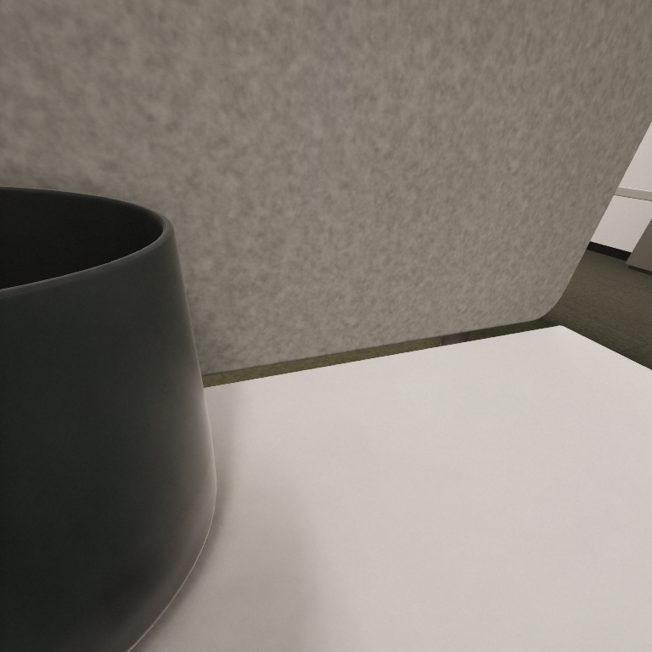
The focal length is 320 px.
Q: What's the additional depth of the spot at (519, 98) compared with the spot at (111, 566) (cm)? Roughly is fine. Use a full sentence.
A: The depth of the spot at (519, 98) exceeds that of the spot at (111, 566) by 14 centimeters.
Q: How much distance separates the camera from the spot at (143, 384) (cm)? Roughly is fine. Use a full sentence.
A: The z-distance from the camera to the spot at (143, 384) is 8 centimeters.
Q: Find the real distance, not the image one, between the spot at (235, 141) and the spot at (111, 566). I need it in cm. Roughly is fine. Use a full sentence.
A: The vector from the spot at (235, 141) to the spot at (111, 566) has a length of 18 centimeters.
